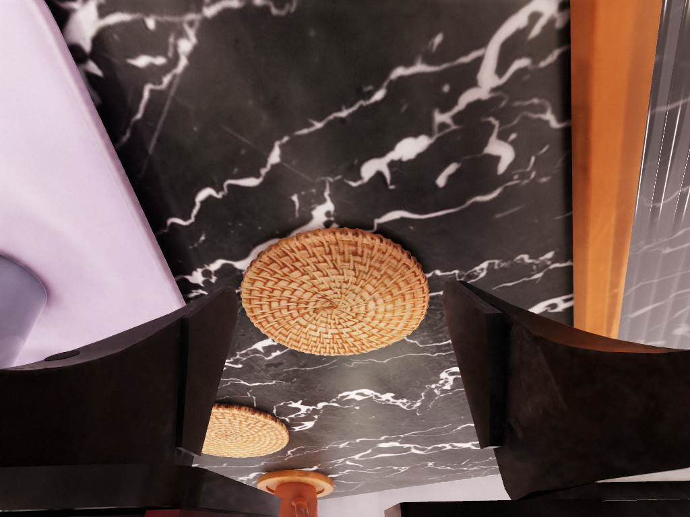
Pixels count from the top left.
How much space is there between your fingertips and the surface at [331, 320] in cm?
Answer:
5.6
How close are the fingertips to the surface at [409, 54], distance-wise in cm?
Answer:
8.3
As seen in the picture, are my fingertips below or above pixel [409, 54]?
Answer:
below
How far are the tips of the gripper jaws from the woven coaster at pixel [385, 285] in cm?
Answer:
3.8
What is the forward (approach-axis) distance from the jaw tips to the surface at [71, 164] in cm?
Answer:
2.9
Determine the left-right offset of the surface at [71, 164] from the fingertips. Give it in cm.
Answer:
left 10.3
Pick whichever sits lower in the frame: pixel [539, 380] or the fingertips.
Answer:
pixel [539, 380]
